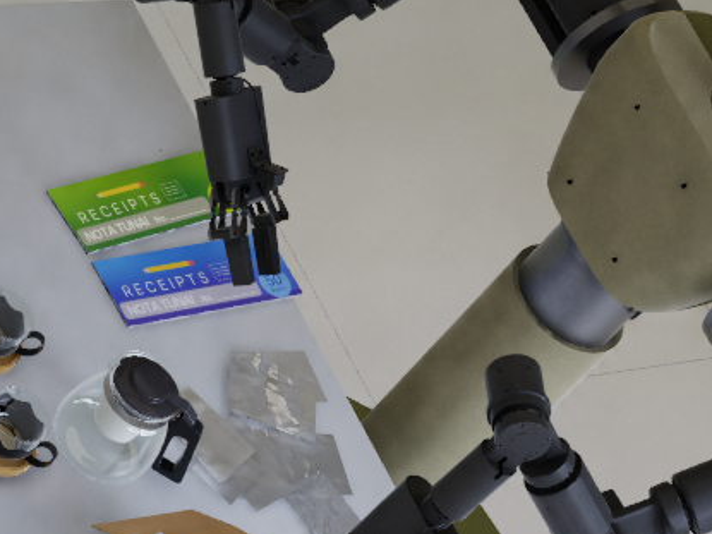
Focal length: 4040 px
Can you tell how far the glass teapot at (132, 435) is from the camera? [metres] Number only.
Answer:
4.42
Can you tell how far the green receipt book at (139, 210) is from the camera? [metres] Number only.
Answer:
4.77
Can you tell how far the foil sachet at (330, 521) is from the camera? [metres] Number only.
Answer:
4.63
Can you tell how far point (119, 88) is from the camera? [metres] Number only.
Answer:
4.89
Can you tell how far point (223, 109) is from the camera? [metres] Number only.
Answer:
4.43
